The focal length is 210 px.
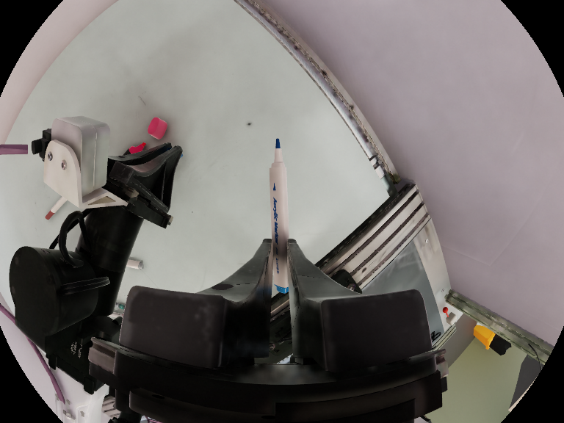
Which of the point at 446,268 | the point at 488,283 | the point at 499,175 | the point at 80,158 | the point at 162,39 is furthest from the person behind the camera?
the point at 446,268

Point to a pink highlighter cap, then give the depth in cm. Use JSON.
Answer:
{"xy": [153, 129], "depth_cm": 23.3}

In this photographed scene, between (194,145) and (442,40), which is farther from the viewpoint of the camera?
(194,145)

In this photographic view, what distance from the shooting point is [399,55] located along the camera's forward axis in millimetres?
192

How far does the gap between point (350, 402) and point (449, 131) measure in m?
0.321

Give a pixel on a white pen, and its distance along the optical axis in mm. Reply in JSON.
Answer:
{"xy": [275, 179], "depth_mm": 140}

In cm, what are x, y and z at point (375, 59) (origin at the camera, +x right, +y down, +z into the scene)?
(13.9, -22.4, 23.2)

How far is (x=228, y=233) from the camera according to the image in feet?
1.004

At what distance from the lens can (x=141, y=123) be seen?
0.254m

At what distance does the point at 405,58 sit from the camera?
0.619ft

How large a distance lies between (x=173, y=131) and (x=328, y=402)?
333mm

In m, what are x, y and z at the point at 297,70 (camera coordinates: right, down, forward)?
(0.026, -0.229, 0.286)

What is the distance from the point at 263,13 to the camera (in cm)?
29.1

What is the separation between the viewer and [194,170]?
0.929ft

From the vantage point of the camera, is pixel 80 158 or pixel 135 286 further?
pixel 80 158

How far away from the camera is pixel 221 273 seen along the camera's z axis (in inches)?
12.33

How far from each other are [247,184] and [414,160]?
0.294 metres

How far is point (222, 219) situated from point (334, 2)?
0.373 metres

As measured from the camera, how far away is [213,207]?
29.6cm
